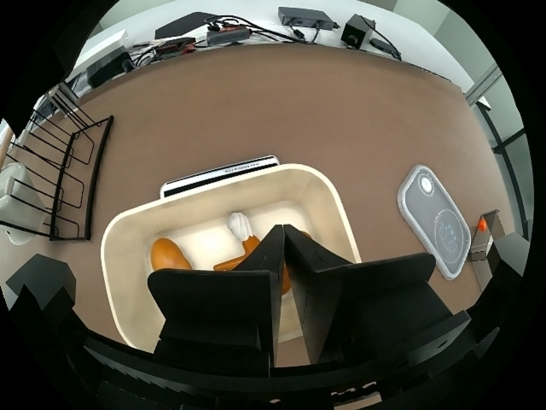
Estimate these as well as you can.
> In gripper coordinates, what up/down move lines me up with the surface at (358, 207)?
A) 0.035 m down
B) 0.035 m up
A
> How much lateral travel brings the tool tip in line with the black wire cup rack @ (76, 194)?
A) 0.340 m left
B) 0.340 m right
A
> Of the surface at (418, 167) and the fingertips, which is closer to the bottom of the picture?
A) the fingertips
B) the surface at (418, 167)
A
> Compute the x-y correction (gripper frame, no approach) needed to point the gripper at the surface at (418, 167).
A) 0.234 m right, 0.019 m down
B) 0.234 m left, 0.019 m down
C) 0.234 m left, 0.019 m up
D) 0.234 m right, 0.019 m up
D
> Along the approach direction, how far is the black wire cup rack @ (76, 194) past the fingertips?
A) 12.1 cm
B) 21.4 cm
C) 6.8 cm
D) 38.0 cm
A
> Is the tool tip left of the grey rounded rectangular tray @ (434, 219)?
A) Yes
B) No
A
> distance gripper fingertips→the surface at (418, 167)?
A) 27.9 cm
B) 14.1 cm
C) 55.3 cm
A
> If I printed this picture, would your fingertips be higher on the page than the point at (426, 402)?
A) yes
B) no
A
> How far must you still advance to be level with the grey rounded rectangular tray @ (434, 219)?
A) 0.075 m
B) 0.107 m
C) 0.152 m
B
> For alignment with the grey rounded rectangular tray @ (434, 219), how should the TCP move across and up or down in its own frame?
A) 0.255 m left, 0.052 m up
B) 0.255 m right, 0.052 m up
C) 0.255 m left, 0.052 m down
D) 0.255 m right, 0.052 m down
D
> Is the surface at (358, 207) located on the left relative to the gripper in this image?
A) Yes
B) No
B
